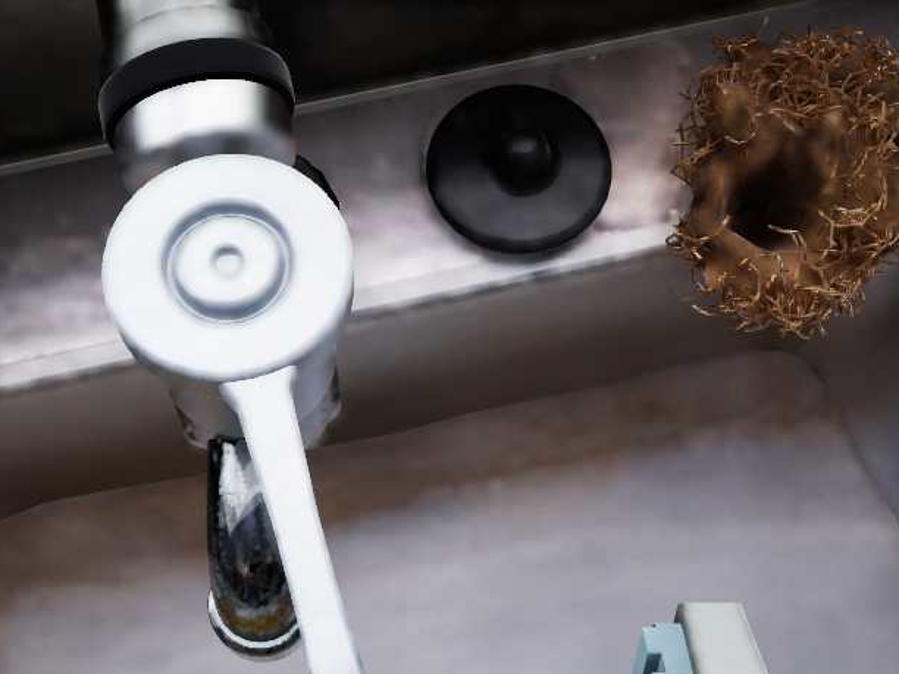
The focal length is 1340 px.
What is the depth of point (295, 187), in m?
0.154
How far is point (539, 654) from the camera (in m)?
0.418
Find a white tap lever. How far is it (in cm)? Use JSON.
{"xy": [215, 310], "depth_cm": 15.0}
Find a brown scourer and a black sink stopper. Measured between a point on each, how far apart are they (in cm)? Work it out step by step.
Brown scourer: at (811, 113), depth ~ 32.4 cm
Black sink stopper: at (508, 153), depth ~ 32.8 cm
Difference across the image ~ 7.3 cm
Depth difference = 32.8 - 32.4 = 0.4 cm
Straight-line distance = sqrt(difference across the image**2 + depth difference**2) = sqrt(7.3**2 + 0.4**2) = 7.3 cm
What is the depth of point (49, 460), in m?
0.390
